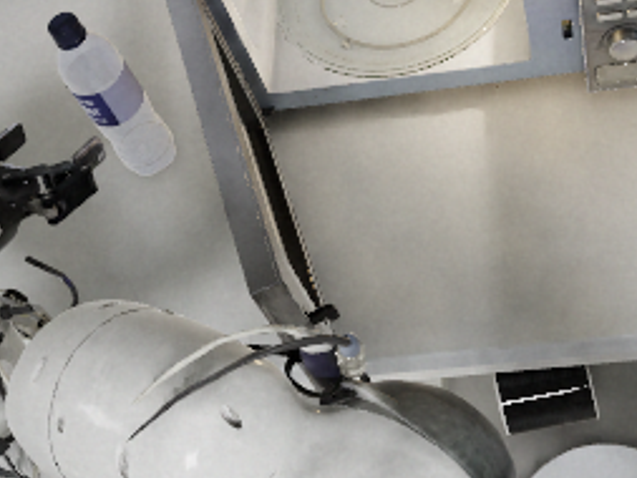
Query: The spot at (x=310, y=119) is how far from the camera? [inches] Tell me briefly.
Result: 45.7 inches or so.
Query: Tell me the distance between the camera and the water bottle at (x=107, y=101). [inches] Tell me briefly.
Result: Roughly 41.9 inches.
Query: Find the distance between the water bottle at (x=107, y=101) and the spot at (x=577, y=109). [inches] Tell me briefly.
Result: Just about 18.6 inches.
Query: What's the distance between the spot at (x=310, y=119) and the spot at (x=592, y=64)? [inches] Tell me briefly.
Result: roughly 12.1 inches
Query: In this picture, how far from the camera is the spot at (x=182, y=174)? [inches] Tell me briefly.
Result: About 46.0 inches.
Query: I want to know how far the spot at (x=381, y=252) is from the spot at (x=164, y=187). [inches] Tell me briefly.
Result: About 10.4 inches, straight-line.
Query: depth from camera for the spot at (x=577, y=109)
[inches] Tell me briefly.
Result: 42.4 inches from the camera.
